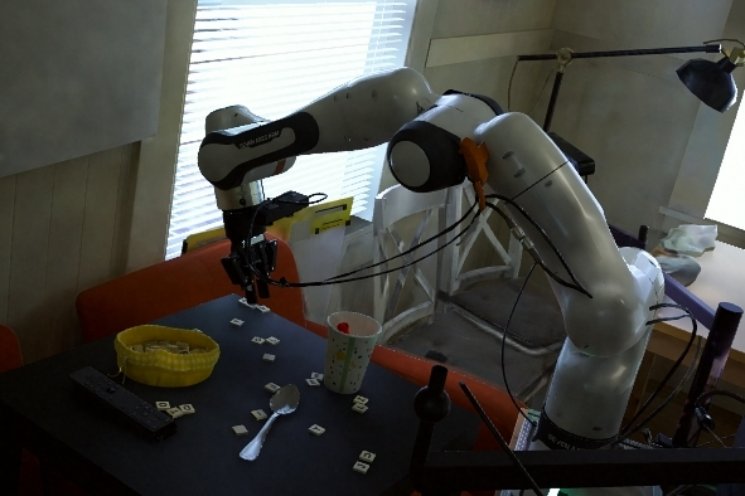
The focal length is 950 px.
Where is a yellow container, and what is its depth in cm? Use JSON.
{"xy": [170, 365], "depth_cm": 142.2}
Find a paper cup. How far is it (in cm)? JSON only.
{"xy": [354, 360], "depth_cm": 149.4}
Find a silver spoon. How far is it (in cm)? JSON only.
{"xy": [282, 399], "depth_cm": 145.2}
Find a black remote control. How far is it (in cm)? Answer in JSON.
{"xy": [93, 382], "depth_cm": 136.0}
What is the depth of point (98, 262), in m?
1.868
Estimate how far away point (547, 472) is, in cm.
75.0
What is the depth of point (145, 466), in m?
1.242
